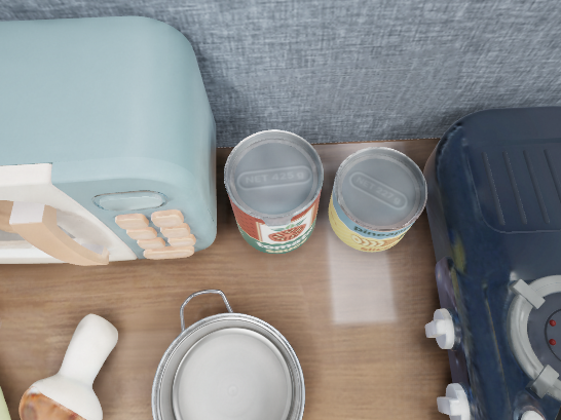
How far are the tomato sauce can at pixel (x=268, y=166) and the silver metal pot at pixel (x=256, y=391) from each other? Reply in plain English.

About 6.3 inches apart.

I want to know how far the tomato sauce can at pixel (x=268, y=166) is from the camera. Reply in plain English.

12.0 inches.

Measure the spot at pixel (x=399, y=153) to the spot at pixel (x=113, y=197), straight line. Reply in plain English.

Somewhere around 8.0 inches.

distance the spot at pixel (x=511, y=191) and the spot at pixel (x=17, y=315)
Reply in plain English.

About 15.1 inches apart.

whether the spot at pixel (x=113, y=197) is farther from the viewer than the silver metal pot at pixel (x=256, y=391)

No

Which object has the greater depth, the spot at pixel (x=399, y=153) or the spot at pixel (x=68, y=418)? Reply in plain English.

The spot at pixel (x=399, y=153) is further away.

